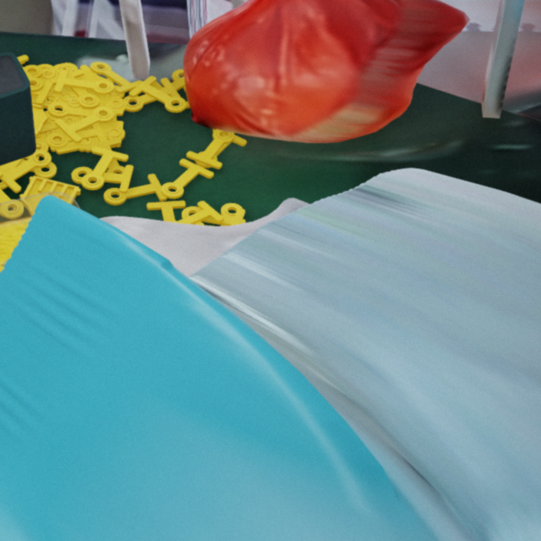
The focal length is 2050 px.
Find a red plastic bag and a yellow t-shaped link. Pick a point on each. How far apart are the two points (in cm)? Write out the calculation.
Red plastic bag: at (298, 41), depth: about 183.9 cm
Yellow t-shaped link: at (111, 192), depth: about 182.3 cm
Difference across the image: about 21.5 cm
Depth difference = 183.9 - 182.3 = 1.6 cm
Straight-line distance = sqrt(difference across the image^2 + depth difference^2) = sqrt(21.5^2 + 1.6^2) = 21.6 cm
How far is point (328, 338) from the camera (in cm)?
114.8
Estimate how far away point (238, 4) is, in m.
1.986
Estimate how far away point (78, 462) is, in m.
1.014
